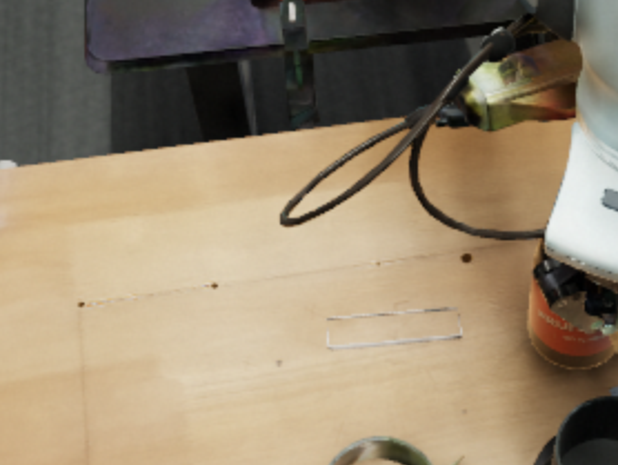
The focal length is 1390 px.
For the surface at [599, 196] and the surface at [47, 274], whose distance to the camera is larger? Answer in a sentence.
In this photo, of the surface at [599, 196] and the surface at [47, 274], the more distant one is the surface at [47, 274].
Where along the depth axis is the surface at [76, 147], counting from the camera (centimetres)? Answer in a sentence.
The camera sees the surface at [76, 147] at a depth of 230.0 centimetres.
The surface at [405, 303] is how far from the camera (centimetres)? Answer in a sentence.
From the viewpoint of this photo, the surface at [405, 303] is 106.3 centimetres away.
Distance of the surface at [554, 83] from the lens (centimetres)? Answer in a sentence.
The distance from the camera to the surface at [554, 83] comes out to 74.6 centimetres.
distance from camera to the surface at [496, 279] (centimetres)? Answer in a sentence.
The depth of the surface at [496, 279] is 106.8 centimetres.
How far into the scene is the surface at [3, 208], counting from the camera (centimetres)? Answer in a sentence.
The surface at [3, 208] has a depth from the camera of 114.9 centimetres.
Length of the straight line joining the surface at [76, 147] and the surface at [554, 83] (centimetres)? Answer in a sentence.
The direct distance between the surface at [76, 147] and the surface at [554, 83] works out to 163.5 centimetres.
